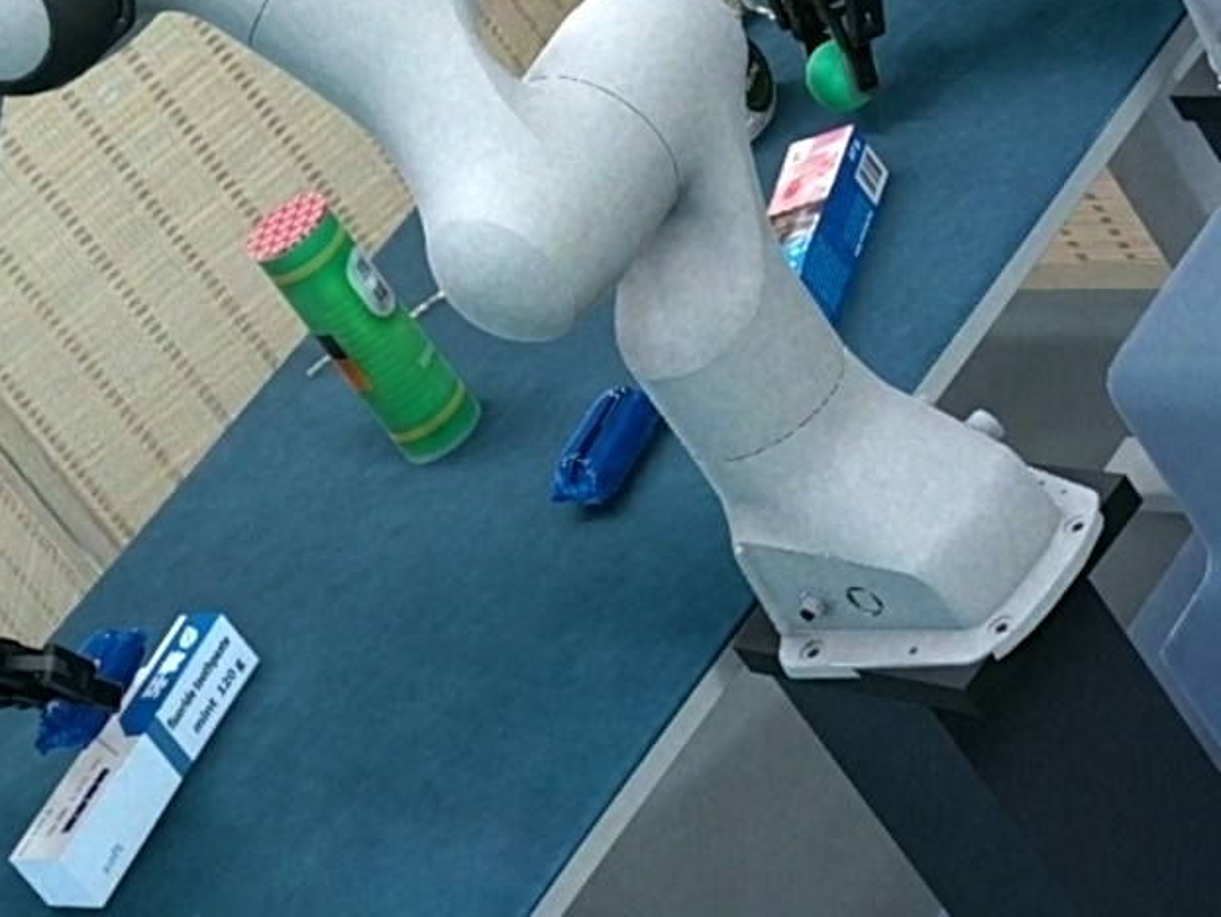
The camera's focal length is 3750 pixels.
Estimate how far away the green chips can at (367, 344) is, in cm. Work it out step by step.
Actual span ≈ 6.5 cm
Edges: (337, 368), (409, 313)
Span in the image = √((409 − 337)² + (368 − 313)²) = 91 px
Distance from the camera = focal length × actual span / span in the image = 3750 × 6.5 / 91 = 267.9 cm
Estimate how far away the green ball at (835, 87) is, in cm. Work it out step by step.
Actual span ≈ 4.9 cm
Edges: (814, 51), (849, 109)
Span in the image = √((849 − 814)² + (109 − 51)²) = 68 px
Distance from the camera = focal length × actual span / span in the image = 3750 × 4.9 / 68 = 270.2 cm
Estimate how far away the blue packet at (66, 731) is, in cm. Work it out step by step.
Actual span ≈ 4.0 cm
Edges: (37, 725), (96, 738)
Span in the image = √((96 − 37)² + (738 − 725)²) = 60 px
Distance from the camera = focal length × actual span / span in the image = 3750 × 4.0 / 60 = 250.0 cm
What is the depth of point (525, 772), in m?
2.320
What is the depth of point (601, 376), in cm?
265.8
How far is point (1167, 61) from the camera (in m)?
2.583
